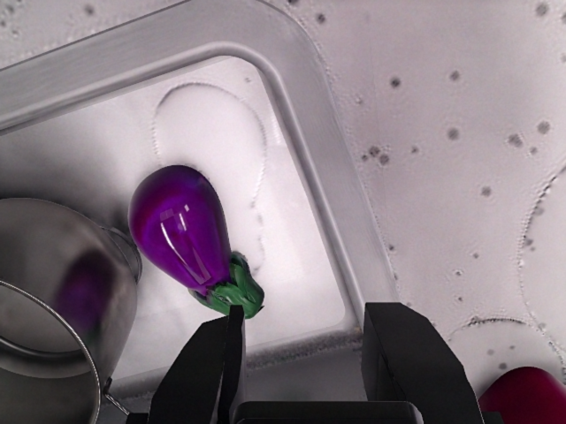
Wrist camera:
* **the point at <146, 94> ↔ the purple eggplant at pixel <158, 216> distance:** 1.9 inches
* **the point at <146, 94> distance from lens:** 10.1 inches
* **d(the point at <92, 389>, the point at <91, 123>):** 4.5 inches
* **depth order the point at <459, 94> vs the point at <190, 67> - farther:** the point at <190, 67>
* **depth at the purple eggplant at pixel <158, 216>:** 10.1 inches
